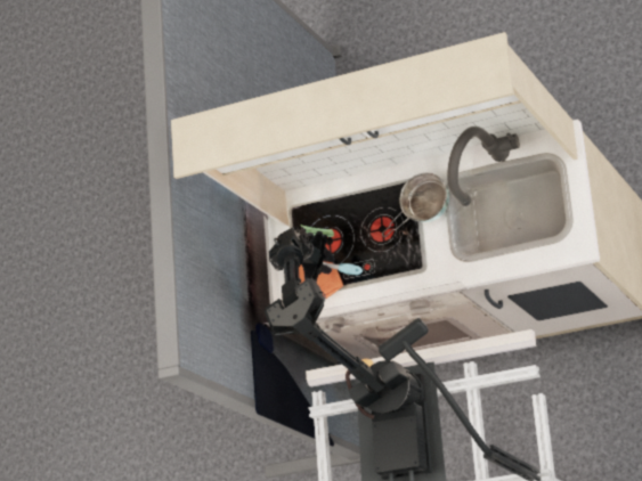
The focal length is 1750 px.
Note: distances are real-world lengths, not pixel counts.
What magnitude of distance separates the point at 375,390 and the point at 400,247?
0.34 metres

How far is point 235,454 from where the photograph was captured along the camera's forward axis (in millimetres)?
4147

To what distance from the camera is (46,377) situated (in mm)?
4434

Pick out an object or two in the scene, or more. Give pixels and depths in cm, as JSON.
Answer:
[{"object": "metal pan", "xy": [429, 202], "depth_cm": 339.2}]

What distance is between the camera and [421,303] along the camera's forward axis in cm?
339.5

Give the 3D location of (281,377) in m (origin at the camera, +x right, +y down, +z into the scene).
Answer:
(-0.083, 0.285, 3.620)

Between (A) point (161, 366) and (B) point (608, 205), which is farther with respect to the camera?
(B) point (608, 205)

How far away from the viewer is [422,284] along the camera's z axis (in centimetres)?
335.6

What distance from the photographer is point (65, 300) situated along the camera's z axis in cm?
447.6

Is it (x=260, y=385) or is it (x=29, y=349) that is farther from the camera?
(x=29, y=349)

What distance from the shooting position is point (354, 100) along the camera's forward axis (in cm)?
302.8

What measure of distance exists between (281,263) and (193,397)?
3.672 feet

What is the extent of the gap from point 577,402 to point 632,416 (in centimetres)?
12.7

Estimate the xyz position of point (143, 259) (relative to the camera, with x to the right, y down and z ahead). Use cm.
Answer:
(-44.9, 4.8, 441.2)

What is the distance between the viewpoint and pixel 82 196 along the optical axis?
454.5 cm

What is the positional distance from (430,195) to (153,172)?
0.54 m

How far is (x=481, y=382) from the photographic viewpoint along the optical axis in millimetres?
3246

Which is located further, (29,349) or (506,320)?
(29,349)
